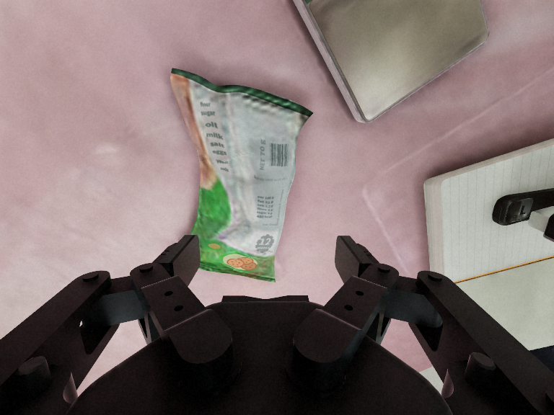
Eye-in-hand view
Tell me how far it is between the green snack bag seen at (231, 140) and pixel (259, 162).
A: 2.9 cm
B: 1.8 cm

A

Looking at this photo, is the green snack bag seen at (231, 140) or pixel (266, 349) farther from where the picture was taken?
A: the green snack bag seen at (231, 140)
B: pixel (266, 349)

A

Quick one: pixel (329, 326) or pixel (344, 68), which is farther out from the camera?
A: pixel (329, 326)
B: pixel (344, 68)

B

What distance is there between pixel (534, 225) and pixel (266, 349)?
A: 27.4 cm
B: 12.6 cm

A

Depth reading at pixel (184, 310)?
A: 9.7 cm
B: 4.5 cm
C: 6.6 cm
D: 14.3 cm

C

